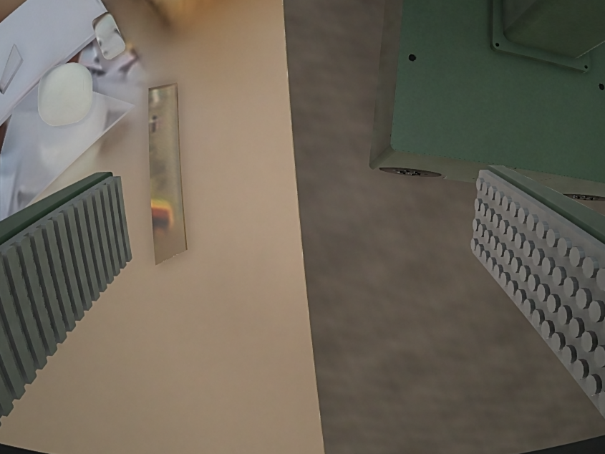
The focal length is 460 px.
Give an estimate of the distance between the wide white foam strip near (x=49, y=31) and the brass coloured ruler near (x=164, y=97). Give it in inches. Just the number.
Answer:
4.2
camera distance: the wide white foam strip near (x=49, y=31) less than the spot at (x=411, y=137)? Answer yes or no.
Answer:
Yes
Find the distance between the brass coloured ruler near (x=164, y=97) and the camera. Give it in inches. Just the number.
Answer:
10.6
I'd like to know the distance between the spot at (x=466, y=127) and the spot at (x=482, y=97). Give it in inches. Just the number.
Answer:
2.2
